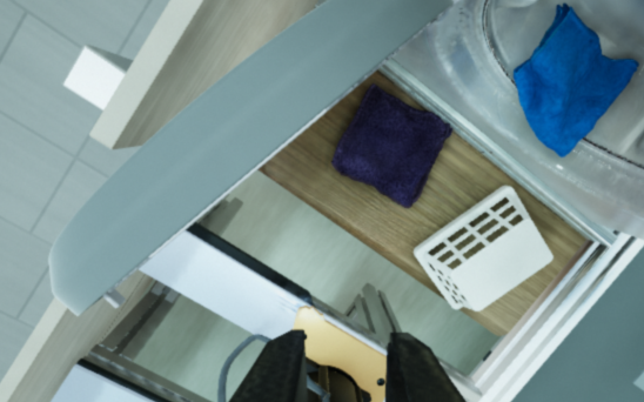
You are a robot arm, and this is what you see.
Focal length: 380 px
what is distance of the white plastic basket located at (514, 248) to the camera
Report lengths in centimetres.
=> 40.6 centimetres, roughly.
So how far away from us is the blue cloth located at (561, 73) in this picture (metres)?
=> Close to 0.298 metres.
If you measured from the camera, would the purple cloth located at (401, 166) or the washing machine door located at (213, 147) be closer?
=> The washing machine door, I think.
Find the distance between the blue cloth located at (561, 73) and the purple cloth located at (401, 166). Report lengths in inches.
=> It's about 7.2 inches.
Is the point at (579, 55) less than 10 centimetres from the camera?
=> No
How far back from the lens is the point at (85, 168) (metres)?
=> The depth is 1.299 metres.
